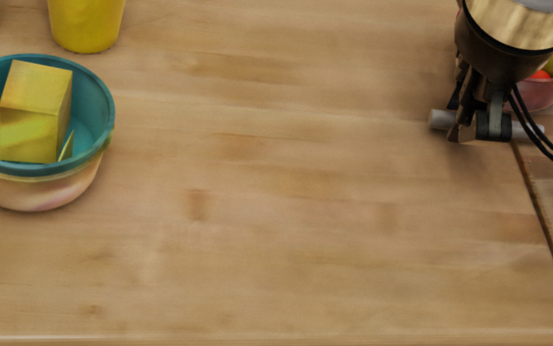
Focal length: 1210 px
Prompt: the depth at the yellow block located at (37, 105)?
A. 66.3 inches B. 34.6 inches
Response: B

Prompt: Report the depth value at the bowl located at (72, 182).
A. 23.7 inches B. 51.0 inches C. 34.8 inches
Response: C

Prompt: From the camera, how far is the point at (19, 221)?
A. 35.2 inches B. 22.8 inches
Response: A

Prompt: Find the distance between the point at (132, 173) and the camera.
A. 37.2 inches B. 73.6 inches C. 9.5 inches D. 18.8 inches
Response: A

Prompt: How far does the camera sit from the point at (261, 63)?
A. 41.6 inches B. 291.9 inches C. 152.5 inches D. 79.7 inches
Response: A

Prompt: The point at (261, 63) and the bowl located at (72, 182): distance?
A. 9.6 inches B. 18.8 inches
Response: A

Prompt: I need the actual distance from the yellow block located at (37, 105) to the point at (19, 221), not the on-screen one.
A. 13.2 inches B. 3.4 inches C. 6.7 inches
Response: B

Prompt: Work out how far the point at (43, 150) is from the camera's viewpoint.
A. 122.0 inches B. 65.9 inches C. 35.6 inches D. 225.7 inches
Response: C

